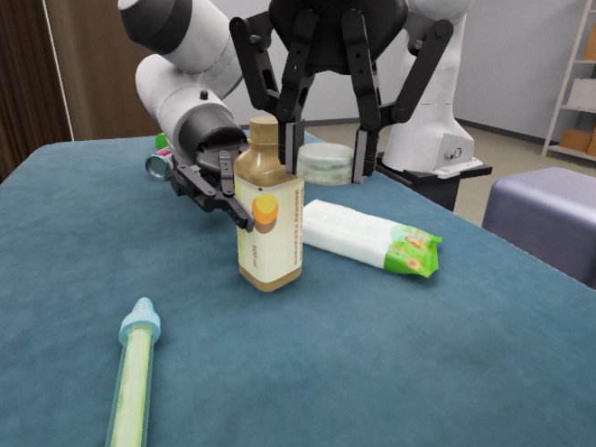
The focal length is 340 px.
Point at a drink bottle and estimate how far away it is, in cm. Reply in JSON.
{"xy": [270, 203], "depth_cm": 32.4}
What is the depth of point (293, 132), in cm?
22.9
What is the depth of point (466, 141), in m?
0.725
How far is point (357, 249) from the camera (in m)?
0.416
